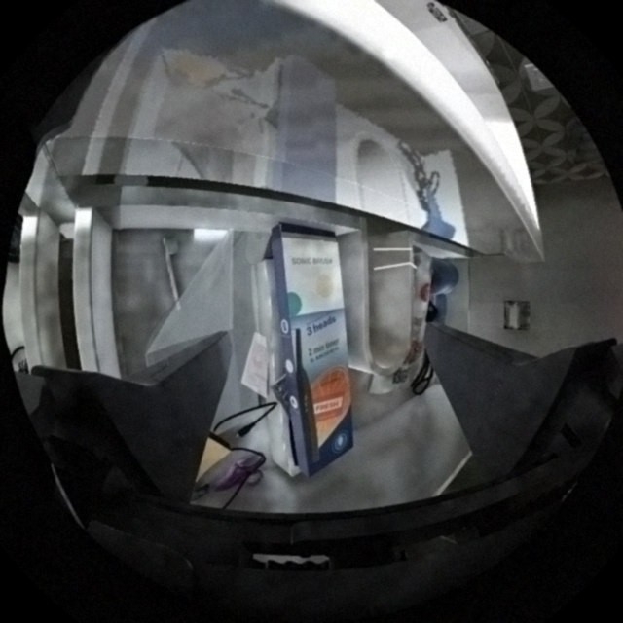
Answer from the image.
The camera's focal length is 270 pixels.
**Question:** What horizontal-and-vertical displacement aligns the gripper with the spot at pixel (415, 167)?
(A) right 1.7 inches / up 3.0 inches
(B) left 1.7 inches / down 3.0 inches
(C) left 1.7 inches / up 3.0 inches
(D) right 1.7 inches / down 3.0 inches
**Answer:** A

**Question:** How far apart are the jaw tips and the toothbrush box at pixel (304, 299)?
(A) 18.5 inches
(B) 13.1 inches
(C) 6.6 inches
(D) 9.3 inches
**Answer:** C

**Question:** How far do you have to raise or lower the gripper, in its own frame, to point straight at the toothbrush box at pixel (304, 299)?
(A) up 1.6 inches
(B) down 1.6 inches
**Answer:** B

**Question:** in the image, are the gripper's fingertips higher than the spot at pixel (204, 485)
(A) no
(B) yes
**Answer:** B

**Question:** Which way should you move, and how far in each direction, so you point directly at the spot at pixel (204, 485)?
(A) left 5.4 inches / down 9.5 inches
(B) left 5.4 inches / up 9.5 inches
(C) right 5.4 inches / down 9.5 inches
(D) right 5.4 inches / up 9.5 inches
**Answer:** A

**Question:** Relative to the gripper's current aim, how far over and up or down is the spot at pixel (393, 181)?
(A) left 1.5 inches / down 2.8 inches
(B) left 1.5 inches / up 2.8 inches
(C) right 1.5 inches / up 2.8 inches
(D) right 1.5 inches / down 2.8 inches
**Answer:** C

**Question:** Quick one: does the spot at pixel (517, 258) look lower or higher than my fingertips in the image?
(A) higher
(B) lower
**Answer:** A

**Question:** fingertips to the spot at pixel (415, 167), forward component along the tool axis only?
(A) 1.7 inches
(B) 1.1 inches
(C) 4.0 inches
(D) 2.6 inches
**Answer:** B

